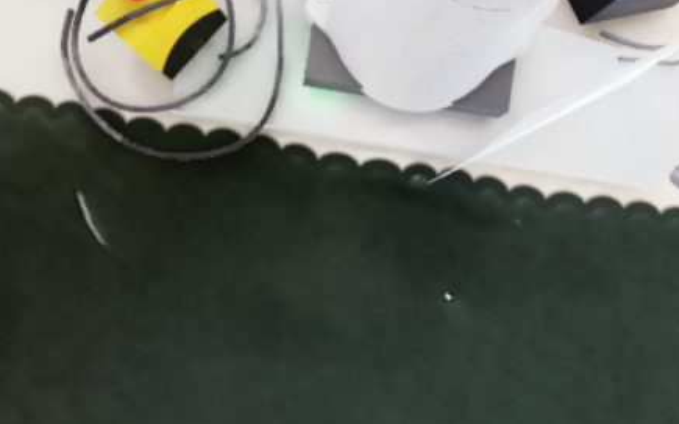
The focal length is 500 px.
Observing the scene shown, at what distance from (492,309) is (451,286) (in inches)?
1.64

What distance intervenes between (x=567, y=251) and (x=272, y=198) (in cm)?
26.8

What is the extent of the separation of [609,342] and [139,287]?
0.417m

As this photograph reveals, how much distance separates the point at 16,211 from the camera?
1.293 ft

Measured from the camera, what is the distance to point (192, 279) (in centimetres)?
41.3

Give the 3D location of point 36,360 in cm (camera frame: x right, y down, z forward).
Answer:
(-25.5, 12.6, 38.7)

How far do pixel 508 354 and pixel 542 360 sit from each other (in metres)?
0.031

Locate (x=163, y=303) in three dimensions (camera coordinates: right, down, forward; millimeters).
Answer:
(-152, 79, 407)

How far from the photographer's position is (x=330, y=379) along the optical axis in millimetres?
425

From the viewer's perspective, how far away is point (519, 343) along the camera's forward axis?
1.487ft

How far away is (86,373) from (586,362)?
436mm

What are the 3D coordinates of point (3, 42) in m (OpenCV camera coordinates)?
(-0.290, -0.146, 0.404)

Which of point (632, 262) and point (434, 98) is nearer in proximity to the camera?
point (434, 98)

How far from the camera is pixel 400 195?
447 millimetres

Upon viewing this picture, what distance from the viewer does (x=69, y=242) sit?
39.9 centimetres

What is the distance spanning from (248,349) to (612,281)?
1.083 feet

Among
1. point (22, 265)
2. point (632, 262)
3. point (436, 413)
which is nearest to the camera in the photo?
point (22, 265)

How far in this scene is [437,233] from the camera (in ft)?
1.476

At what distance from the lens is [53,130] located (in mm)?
404

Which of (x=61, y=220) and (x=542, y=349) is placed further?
(x=542, y=349)

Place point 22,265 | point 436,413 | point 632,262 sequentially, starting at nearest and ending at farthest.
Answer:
point 22,265
point 436,413
point 632,262

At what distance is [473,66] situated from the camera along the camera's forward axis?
37.0 centimetres
